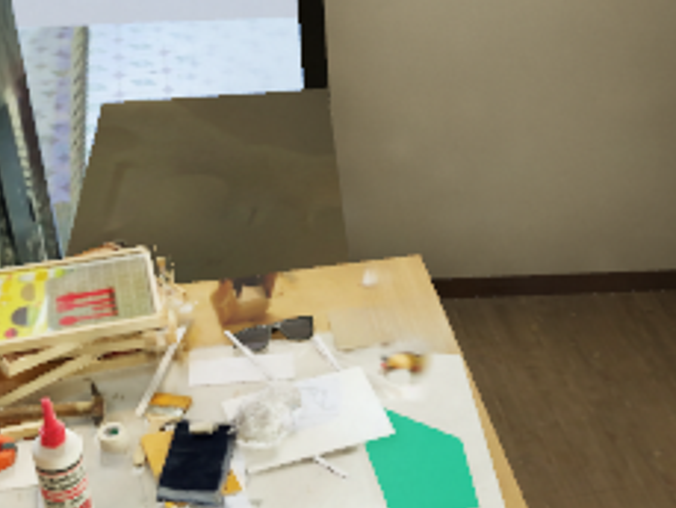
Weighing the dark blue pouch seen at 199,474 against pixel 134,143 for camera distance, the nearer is the dark blue pouch seen at 199,474.
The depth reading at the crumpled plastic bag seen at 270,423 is 1.87 m.
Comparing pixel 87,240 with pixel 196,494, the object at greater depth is pixel 87,240.
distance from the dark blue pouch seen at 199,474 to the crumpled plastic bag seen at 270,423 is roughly 0.13 m
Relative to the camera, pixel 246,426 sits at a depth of 1.87 m.
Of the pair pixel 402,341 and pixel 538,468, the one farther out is pixel 538,468.
